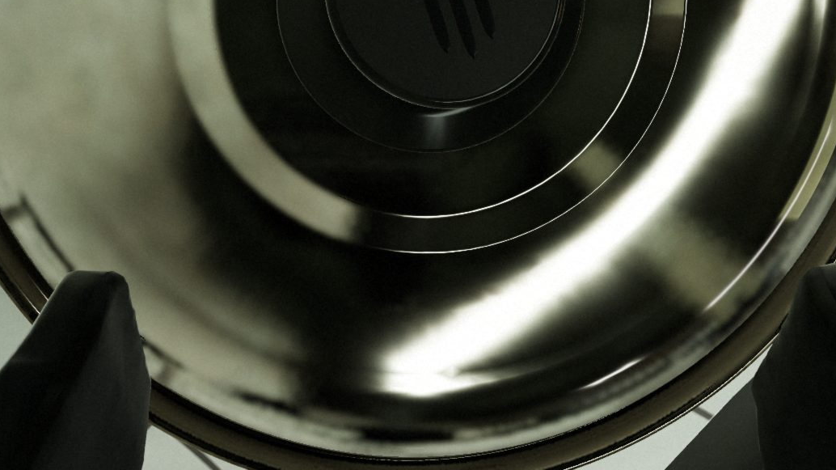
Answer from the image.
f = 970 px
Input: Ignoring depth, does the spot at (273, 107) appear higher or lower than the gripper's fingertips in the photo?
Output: In the photo, the spot at (273, 107) appears higher than the gripper's fingertips.
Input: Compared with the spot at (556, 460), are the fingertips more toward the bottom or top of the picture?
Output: The fingertips are nearer the top of the picture than the spot at (556, 460).
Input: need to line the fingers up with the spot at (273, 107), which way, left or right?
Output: Easy: left.
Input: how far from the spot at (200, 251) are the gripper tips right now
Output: Around 8.8 centimeters, I'd say.
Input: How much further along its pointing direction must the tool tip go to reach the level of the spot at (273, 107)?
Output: Looks like 6.9 centimeters.
